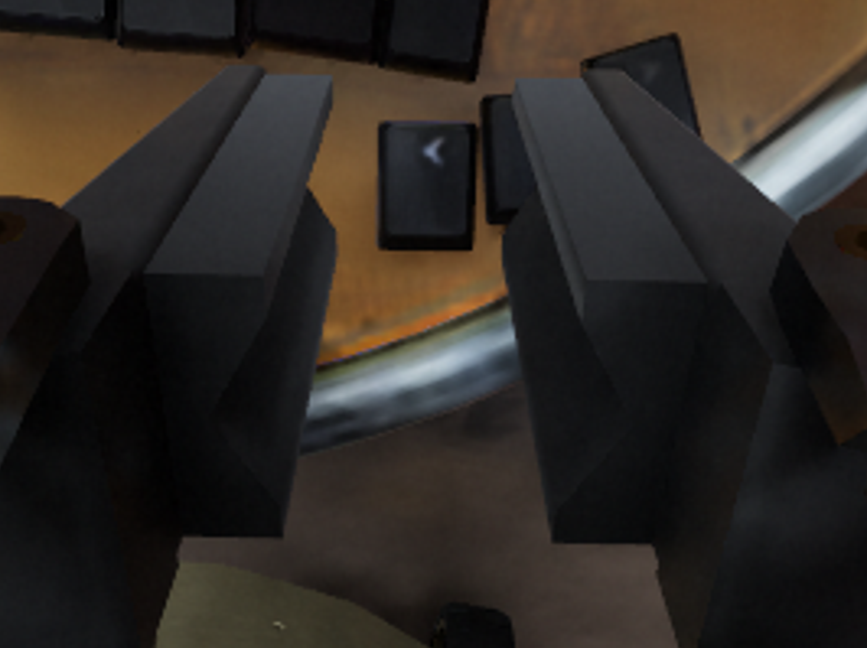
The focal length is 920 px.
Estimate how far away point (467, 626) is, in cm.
60.0
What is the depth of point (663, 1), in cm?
12.6
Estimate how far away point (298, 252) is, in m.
0.096
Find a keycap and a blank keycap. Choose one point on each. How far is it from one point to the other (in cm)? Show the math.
Keycap: pixel (431, 164), depth ≈ 12.7 cm
Blank keycap: pixel (197, 8), depth ≈ 12.4 cm
Gap across the image ≈ 3.8 cm
Depth gap = 12.7 - 12.4 = 0.3 cm
Total distance = sqrt(gap across the image^2 + depth gap^2) = sqrt(3.8^2 + 0.3^2) = 3.8 cm
